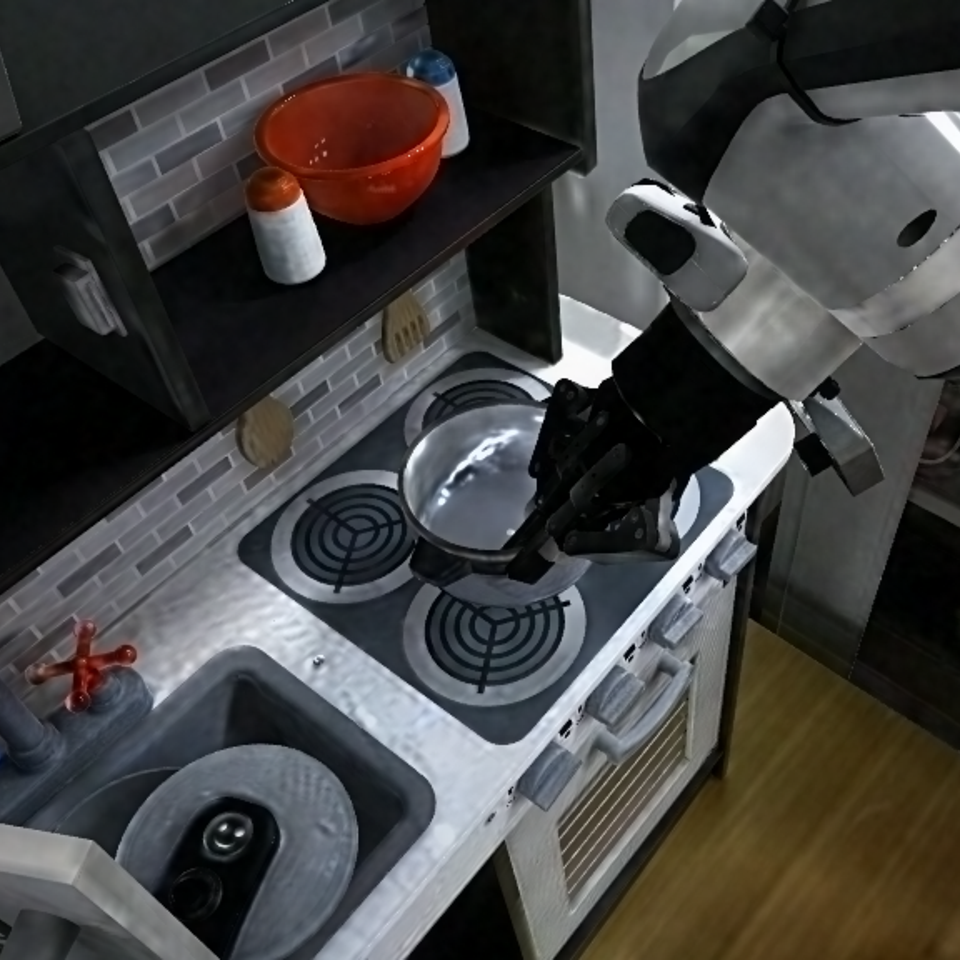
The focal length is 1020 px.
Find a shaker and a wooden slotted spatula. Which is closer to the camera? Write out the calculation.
Shaker: pixel (272, 215), depth ~ 52.9 cm
Wooden slotted spatula: pixel (404, 312), depth ~ 75.6 cm
Depths: 52.9 < 75.6
Closer to the camera: shaker
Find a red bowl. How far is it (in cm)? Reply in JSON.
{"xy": [335, 135], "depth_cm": 61.8}
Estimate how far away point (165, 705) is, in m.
0.626
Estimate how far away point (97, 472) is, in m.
0.477
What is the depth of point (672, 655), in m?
0.779
